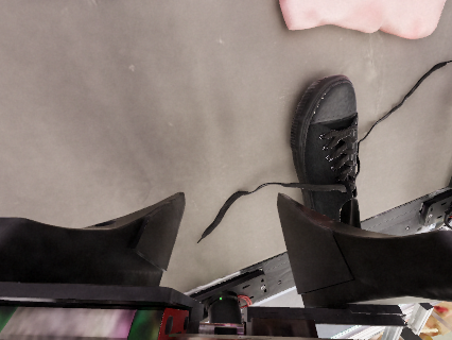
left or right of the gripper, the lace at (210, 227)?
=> left
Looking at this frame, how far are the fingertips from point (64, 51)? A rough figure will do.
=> roughly 22 cm
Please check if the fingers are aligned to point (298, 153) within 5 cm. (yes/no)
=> no
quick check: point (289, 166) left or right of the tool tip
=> right
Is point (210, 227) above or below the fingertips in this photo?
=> below
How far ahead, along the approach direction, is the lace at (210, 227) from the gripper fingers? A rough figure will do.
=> roughly 3 cm
